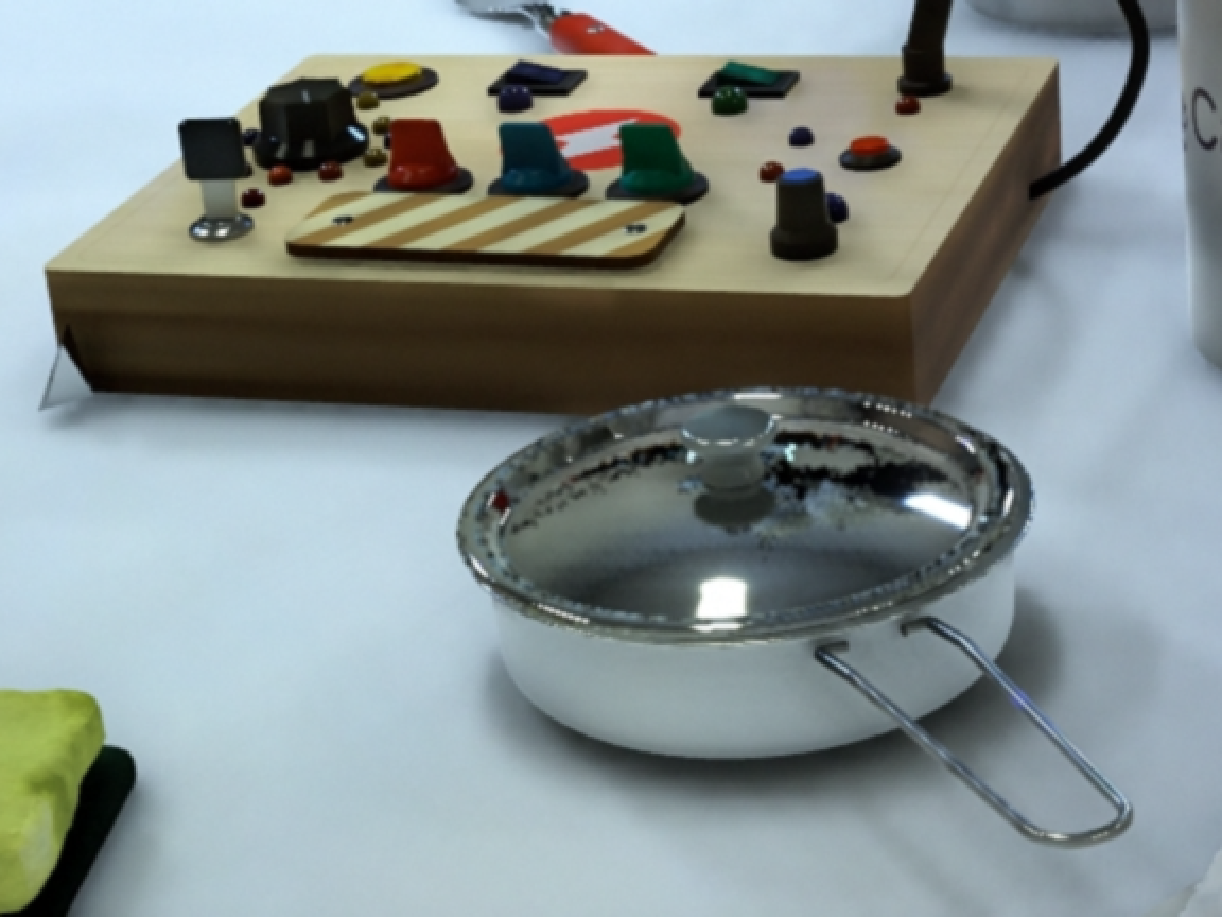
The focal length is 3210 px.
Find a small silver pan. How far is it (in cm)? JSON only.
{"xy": [592, 667], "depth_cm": 53.0}
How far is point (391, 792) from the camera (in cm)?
53.6
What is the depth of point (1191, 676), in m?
0.541
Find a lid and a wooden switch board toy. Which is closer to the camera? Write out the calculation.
Lid: pixel (643, 506), depth ≈ 55.2 cm
Wooden switch board toy: pixel (832, 209), depth ≈ 67.0 cm
Compare the depths: 55.2 < 67.0
Answer: lid
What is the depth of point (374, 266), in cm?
68.0
